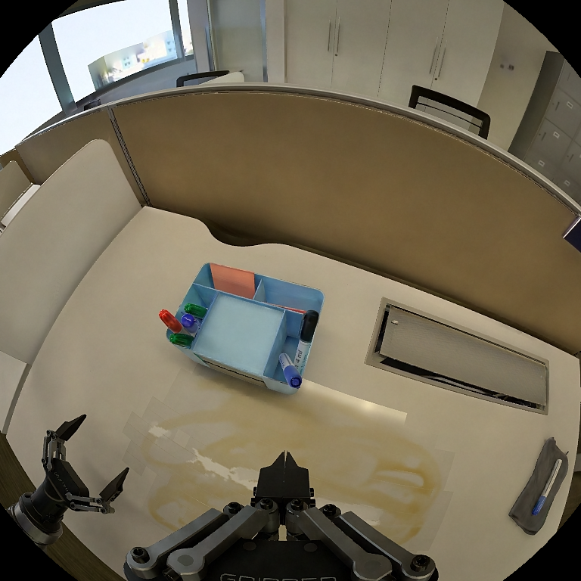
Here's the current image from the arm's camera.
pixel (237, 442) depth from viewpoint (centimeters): 32.6
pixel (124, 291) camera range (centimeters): 46.7
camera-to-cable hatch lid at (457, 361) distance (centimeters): 38.0
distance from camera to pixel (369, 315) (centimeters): 43.8
